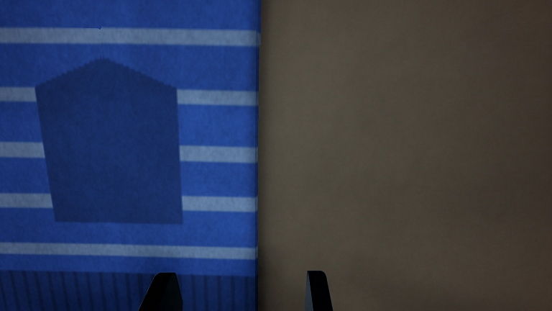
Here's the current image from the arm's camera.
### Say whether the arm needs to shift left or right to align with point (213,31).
Left.

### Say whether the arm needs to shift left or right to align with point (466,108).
Right.

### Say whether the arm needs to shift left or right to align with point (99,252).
Left.

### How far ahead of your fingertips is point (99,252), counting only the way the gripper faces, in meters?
0.032m.

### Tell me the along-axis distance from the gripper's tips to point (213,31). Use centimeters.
6.0cm.

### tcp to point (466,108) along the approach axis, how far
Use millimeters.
52mm.

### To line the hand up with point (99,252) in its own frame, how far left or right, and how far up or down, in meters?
0.079m left, then 0.019m down.

